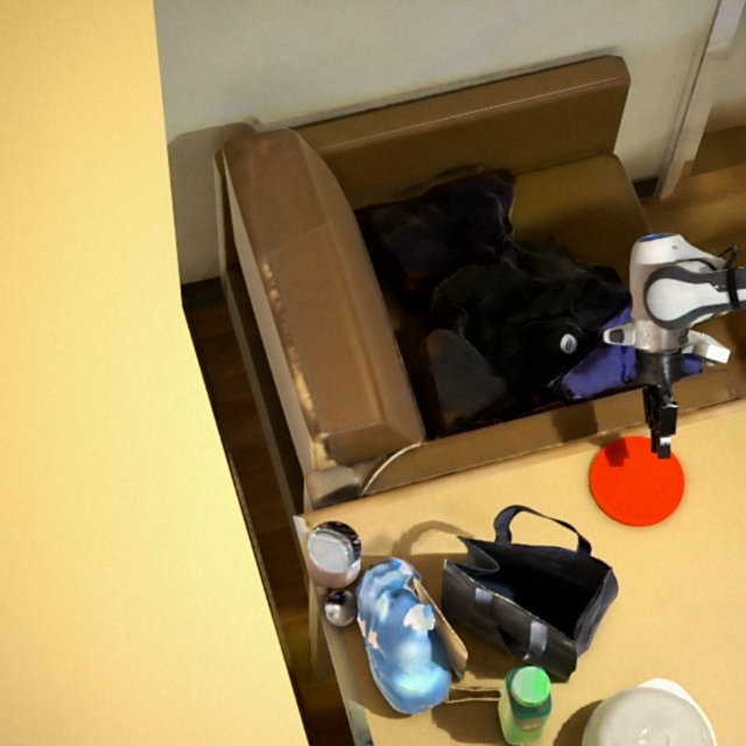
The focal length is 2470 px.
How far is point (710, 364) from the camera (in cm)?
389.0
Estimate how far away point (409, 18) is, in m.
4.217
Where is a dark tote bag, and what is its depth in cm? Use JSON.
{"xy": [562, 617], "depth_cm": 397.8}
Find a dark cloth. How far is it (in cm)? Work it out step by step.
Pixel: (407, 240)
Endpoints: (376, 268), (514, 227)
Size in the image = √((514 − 376)² + (268 − 227)²) = 144 px
Actual size ≈ 26.6 cm
Distance = focal length × actual size ÷ size in the image = 2470 × 26.6 ÷ 144 = 456.3 cm
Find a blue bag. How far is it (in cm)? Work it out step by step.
Pixel: (417, 675)
Endpoints: (376, 562), (426, 710)
Size in the image = √((426 − 376)² + (710 − 562)²) = 156 px
Actual size ≈ 24.6 cm
Distance = focal length × actual size ÷ size in the image = 2470 × 24.6 ÷ 156 = 389.5 cm
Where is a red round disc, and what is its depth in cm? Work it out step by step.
Pixel: (617, 484)
Endpoints: (595, 456), (677, 508)
Size in the image = √((677 − 595)² + (508 − 456)²) = 97 px
Actual size ≈ 15.8 cm
Distance = focal length × actual size ÷ size in the image = 2470 × 15.8 ÷ 97 = 402.3 cm
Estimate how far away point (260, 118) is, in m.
4.403
